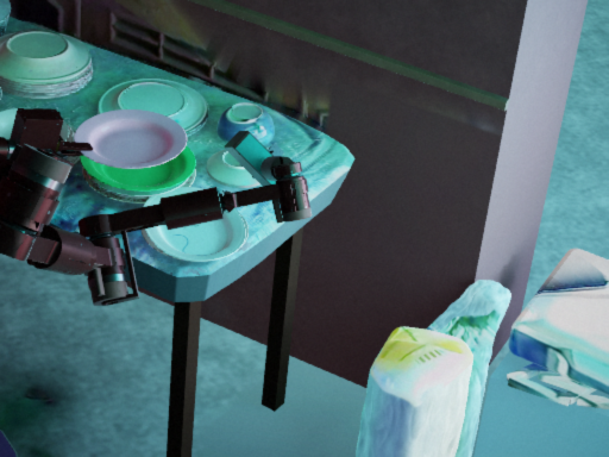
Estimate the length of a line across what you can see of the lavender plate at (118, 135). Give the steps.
Physical size ≈ 23.2 cm
Opposite edges: (73, 139), (186, 139)
Size in the image = 186 - 73 = 113 px
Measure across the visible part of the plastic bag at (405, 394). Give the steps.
Physical size ≈ 22.8 cm
Opposite edges: (367, 389), (466, 404)
Size in the image = √((466 - 367)² + (404 - 389)²) = 100 px
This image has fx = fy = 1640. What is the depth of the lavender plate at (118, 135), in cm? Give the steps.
Distance = focal length · physical size / size in the image = 1640 · 23.2 / 113 = 336.7 cm
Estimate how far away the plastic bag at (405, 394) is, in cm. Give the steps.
Distance = focal length · physical size / size in the image = 1640 · 22.8 / 100 = 373.9 cm
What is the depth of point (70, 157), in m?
3.464
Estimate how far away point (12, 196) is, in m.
2.549
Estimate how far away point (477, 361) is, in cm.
365.3
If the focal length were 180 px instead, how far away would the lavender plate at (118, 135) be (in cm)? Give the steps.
Distance = focal length · physical size / size in the image = 180 · 23.2 / 113 = 37.0 cm
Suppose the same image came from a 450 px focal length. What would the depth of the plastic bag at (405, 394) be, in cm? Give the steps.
Distance = focal length · physical size / size in the image = 450 · 22.8 / 100 = 102.6 cm
